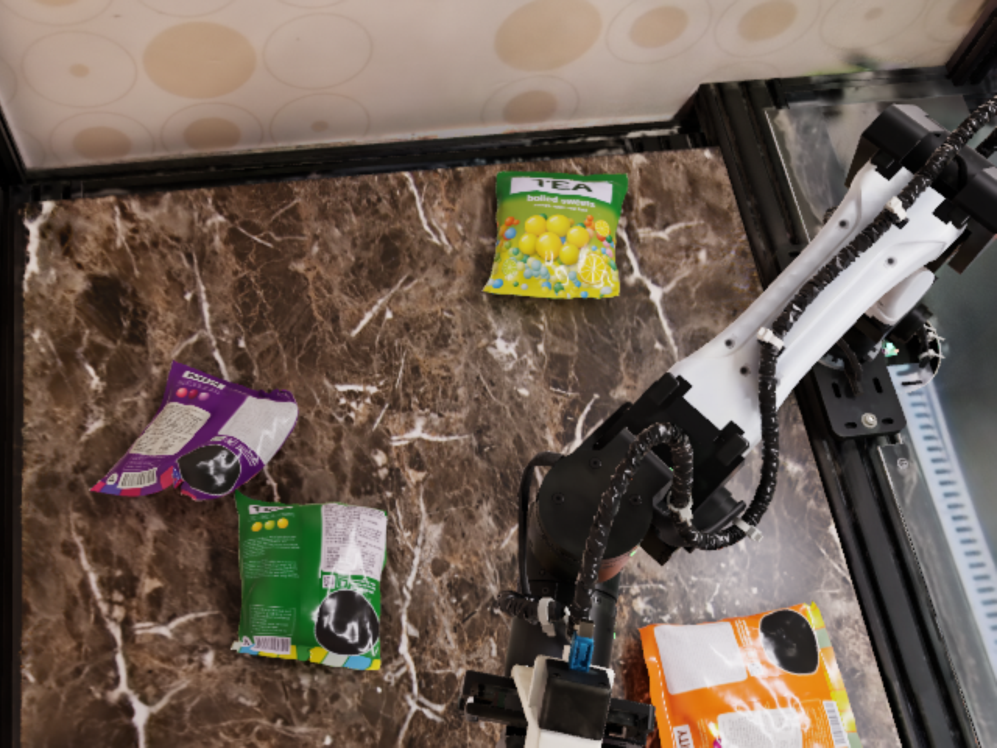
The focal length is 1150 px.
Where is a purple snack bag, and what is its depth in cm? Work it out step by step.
Pixel: (215, 441)
Opposite edges: (153, 417), (250, 479)
Size in pixels = √((250 - 153)² + (479 - 417)²) = 115 px
Physical size ≈ 10.4 cm
Depth = focal length × physical size / size in pixels = 1150 × 10.4 / 115 = 104.0 cm
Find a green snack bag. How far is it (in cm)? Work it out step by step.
Pixel: (337, 582)
Opposite edges: (302, 660), (311, 503)
Size in pixels = √((311 - 302)² + (660 - 503)²) = 157 px
Physical size ≈ 12.6 cm
Depth = focal length × physical size / size in pixels = 1150 × 12.6 / 157 = 92.3 cm
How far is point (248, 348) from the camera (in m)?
1.063
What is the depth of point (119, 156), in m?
1.199
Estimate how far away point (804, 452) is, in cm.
104.5
